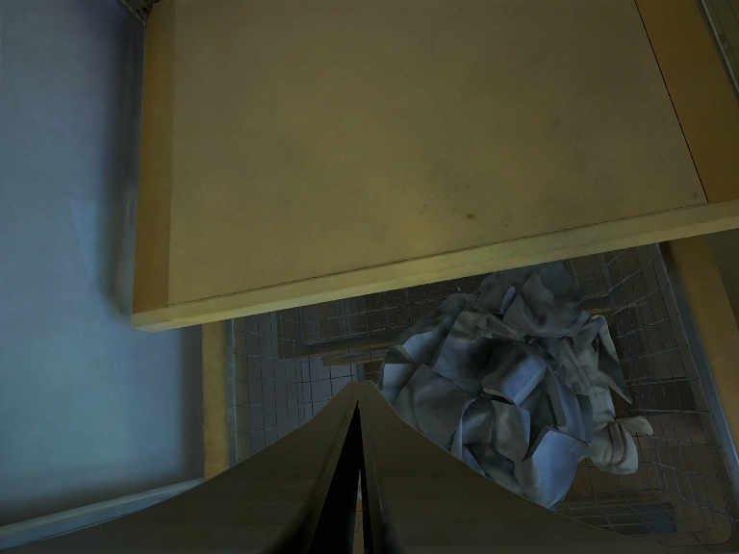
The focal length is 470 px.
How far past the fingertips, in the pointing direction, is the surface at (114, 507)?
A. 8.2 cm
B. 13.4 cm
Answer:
B. 13.4 cm
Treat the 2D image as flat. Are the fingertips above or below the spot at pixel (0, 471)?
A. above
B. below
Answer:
A. above
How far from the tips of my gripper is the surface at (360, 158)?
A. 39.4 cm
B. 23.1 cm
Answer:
A. 39.4 cm
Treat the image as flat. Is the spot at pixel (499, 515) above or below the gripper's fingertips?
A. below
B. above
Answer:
A. below
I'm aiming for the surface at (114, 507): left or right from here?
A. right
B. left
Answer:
B. left
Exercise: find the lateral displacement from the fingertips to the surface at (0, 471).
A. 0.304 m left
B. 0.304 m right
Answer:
A. 0.304 m left
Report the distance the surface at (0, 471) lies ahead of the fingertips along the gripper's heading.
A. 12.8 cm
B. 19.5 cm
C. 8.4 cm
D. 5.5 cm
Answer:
A. 12.8 cm
